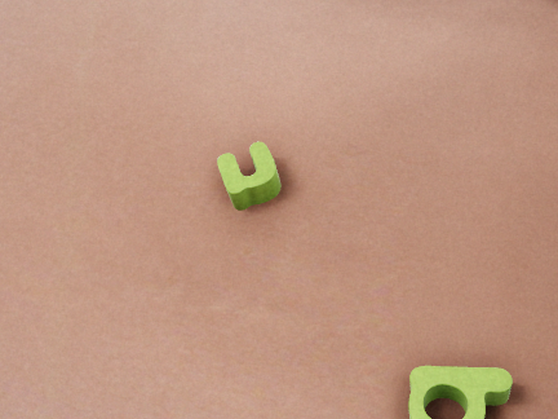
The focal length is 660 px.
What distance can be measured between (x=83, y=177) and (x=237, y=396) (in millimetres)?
129

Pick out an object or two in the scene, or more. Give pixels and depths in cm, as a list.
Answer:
- green letter [452, 382]: 20.0 cm

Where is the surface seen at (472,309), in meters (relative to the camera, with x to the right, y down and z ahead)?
(0.067, 0.035, 0.226)

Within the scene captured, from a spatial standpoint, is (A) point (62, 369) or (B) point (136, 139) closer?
(A) point (62, 369)

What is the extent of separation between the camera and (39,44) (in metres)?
0.364

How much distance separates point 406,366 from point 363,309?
2.6 cm

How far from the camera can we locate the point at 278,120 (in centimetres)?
29.7

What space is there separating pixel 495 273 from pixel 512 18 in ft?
0.471

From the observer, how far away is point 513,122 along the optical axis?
272 mm

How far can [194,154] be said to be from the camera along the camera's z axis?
0.967ft

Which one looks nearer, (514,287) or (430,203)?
(514,287)

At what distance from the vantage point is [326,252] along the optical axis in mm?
251

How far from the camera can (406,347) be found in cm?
22.3

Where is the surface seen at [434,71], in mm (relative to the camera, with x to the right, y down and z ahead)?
(72, -64, 298)

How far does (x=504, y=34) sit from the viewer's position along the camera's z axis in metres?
0.304

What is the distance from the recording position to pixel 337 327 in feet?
0.761

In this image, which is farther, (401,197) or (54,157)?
(54,157)

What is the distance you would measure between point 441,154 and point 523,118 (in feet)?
0.131
